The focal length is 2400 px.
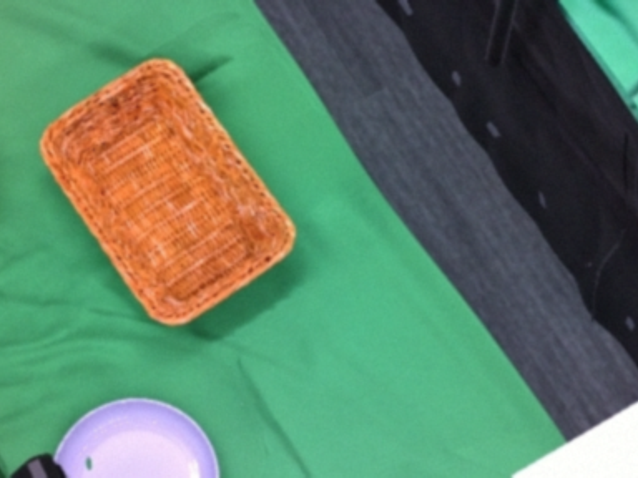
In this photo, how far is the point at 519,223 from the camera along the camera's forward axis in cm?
364.9

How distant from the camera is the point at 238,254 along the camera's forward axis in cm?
290.3

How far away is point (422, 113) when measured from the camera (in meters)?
3.700

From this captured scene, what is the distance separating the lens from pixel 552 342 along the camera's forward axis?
359.7cm

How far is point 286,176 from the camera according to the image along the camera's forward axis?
294.0 centimetres

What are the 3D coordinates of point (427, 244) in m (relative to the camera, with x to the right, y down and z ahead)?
(0.165, 0.009, 3.642)

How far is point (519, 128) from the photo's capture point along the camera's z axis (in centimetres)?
339.2

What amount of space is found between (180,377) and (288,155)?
0.308 m

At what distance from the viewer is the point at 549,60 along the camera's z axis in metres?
3.097

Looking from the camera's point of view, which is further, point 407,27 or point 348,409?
point 407,27

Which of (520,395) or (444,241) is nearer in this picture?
(520,395)

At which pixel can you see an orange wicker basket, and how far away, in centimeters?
(133, 203), 291.8 centimeters

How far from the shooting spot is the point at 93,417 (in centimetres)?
283.9

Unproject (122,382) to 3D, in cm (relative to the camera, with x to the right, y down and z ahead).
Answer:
(-23.6, 17.2, 287.0)

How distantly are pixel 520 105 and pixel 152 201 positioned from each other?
637mm

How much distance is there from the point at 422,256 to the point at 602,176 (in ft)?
1.243

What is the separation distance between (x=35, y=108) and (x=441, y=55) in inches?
31.60
